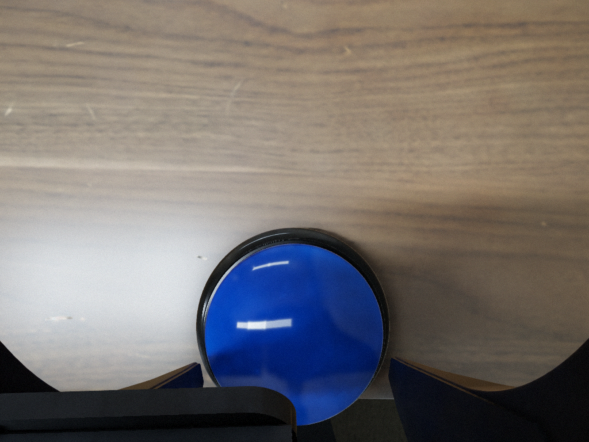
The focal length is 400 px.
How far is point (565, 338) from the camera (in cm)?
19.7
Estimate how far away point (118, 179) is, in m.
0.198
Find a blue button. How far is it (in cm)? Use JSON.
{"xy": [290, 307], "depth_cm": 15.5}
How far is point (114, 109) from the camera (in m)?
0.201
